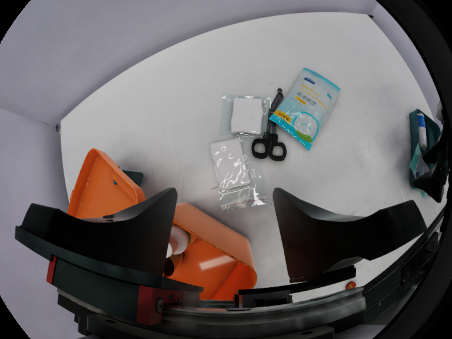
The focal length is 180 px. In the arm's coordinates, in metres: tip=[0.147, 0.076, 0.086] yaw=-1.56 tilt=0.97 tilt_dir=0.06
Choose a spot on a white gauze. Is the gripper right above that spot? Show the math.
White gauze: at (238, 168)
Going straight down, the gripper lands at: (233, 185)
Offset right in the image ≈ 0.010 m
Offset up in the image ≈ 0.030 m
Image right, in the arm's axes = (cos(yaw), sin(yaw)) = (cos(-1.56), sin(-1.56)) = (0.011, -1.000)
Image up, in the arm's axes = (-sin(yaw), cos(yaw)) = (1.000, 0.011)
Move = offset right × image right + offset up × image up = 0.010 × (0.011, -1.000) + 0.030 × (1.000, 0.011) = (0.030, -0.010) m
Goal = tip + move = (0.147, 0.076) + (0.030, -0.010) = (0.177, 0.066) m
Length of the move = √(0.030² + (-0.010)²) = 0.032 m
Lined up (within 0.02 m)? 0.032 ≥ 0.02, so no
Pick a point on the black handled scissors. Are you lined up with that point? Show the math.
Black handled scissors: at (272, 136)
Going straight down, the gripper lands at: (233, 185)
Offset right in the image ≈ 0.072 m
Offset up in the image ≈ 0.083 m
Image right, in the arm's axes = (cos(yaw), sin(yaw)) = (cos(-1.56), sin(-1.56)) = (0.011, -1.000)
Image up, in the arm's axes = (-sin(yaw), cos(yaw)) = (1.000, 0.011)
Move = offset right × image right + offset up × image up = 0.072 × (0.011, -1.000) + 0.083 × (1.000, 0.011) = (0.084, -0.071) m
Goal = tip + move = (0.147, 0.076) + (0.084, -0.071) = (0.231, 0.005) m
Length of the move = √(0.084² + (-0.071)²) = 0.110 m
Lined up (within 0.02 m)? 0.110 ≥ 0.02, so no
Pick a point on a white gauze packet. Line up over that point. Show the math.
White gauze packet: at (243, 110)
Going straight down, the gripper lands at: (233, 185)
Offset right in the image ≈ 0.023 m
Offset up in the image ≈ 0.132 m
Image right, in the arm's axes = (cos(yaw), sin(yaw)) = (cos(-1.56), sin(-1.56)) = (0.011, -1.000)
Image up, in the arm's axes = (-sin(yaw), cos(yaw)) = (1.000, 0.011)
Move = offset right × image right + offset up × image up = 0.023 × (0.011, -1.000) + 0.132 × (1.000, 0.011) = (0.132, -0.022) m
Goal = tip + move = (0.147, 0.076) + (0.132, -0.022) = (0.279, 0.054) m
Length of the move = √(0.132² + (-0.022)²) = 0.134 m
Lined up before the move (within 0.02 m)? 0.134 ≥ 0.02, so no
